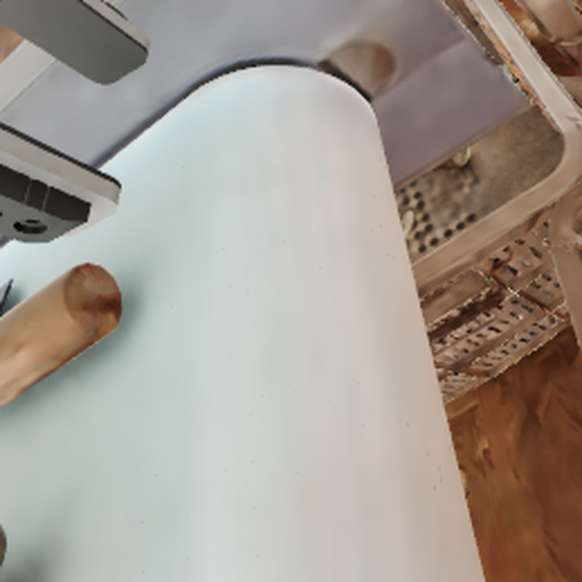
* **the cleaver at (37,329) distance from lens:** 221 mm
* **closer to viewer point (232,389) vs point (30,353):** point (232,389)
* **point (506,194) distance to camera:** 669 mm
* **distance from camera to point (174,205):** 234 mm
* **camera proximity point (32,515) vs point (55,162):** point (55,162)
* **camera range to point (23,169):** 138 mm
